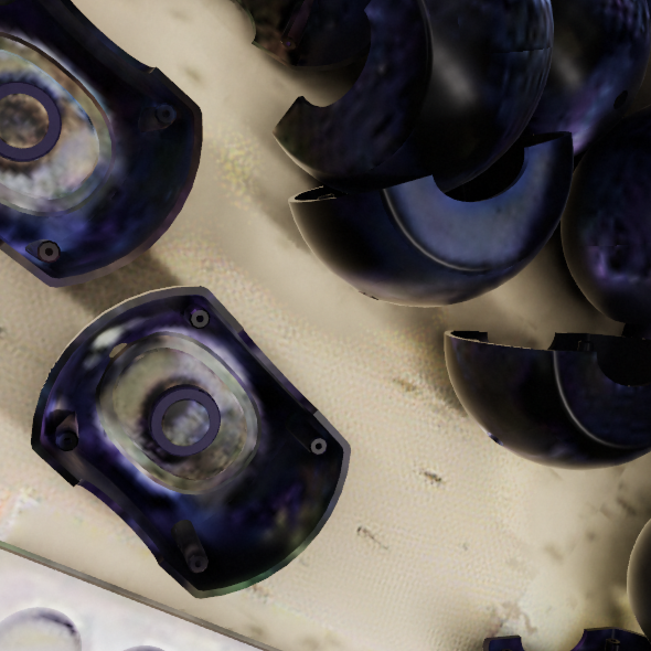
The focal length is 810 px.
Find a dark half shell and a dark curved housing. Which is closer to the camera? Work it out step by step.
Dark half shell: pixel (222, 450), depth ≈ 24.0 cm
Dark curved housing: pixel (452, 20), depth ≈ 18.6 cm
Depths: 18.6 < 24.0
Closer to the camera: dark curved housing
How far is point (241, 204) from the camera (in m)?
0.253
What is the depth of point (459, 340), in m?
0.254
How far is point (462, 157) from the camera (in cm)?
20.7
